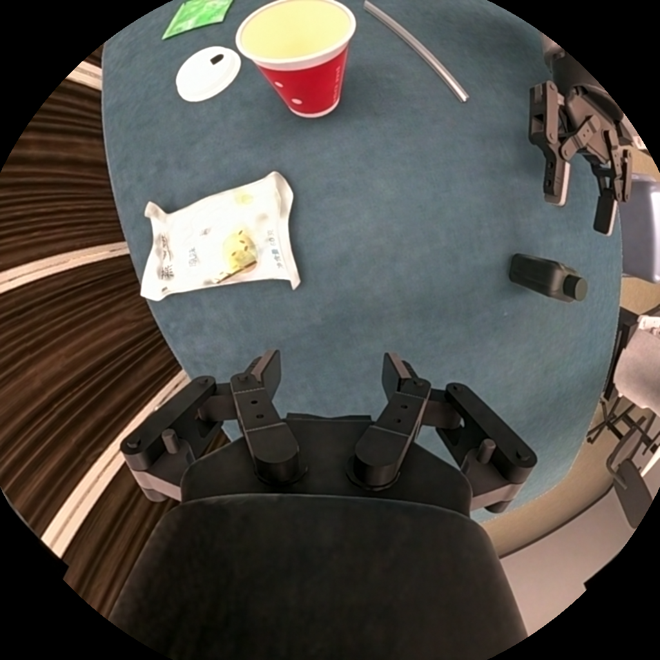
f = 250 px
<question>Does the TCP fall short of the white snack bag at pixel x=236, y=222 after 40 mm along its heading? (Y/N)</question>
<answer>Y</answer>
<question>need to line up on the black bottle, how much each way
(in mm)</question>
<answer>right 205 mm, then up 66 mm</answer>
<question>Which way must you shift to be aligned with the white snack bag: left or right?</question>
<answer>left</answer>
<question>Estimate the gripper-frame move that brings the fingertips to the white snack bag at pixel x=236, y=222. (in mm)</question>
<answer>left 84 mm, then up 100 mm, then forward 70 mm</answer>
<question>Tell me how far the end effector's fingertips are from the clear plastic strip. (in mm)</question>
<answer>around 312 mm</answer>
